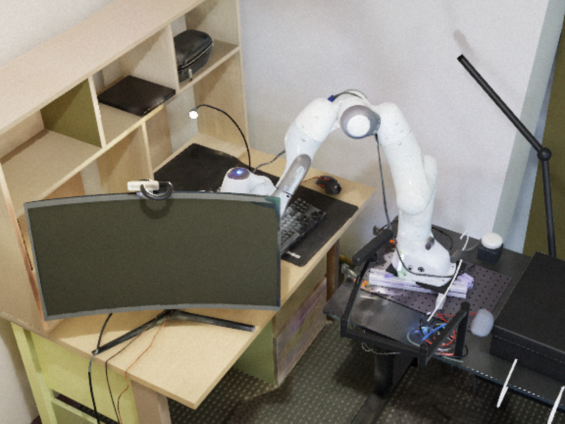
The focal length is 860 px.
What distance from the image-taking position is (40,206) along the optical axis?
243.4cm

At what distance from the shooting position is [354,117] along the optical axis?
8.340 ft

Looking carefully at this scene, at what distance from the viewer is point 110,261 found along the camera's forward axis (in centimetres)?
257.5

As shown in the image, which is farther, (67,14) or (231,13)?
(231,13)

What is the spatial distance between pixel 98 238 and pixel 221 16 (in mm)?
1130

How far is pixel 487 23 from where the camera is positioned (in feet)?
10.243

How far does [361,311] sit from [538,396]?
631 mm

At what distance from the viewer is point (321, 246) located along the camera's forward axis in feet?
10.156

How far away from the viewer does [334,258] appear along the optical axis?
11.977 feet

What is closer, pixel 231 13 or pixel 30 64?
pixel 30 64

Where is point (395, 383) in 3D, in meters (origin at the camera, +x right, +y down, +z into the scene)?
(0.458, 0.693, 3.477)

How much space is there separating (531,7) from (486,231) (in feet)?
3.364

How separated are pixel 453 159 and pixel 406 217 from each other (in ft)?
2.654

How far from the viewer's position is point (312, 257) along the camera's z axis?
3.053 metres

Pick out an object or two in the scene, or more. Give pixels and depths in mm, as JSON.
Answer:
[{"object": "black monitor", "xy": [193, 239], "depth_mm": 2557}, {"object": "black zipped case", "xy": [196, 50], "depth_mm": 3070}, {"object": "black computer mouse", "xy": [324, 183], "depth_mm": 3352}, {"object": "black box", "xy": [524, 353], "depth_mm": 2619}]

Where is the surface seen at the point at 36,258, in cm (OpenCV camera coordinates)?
(-70.9, 13.5, 252.0)

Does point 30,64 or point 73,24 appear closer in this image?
point 30,64

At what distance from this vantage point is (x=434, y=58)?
10.876 ft
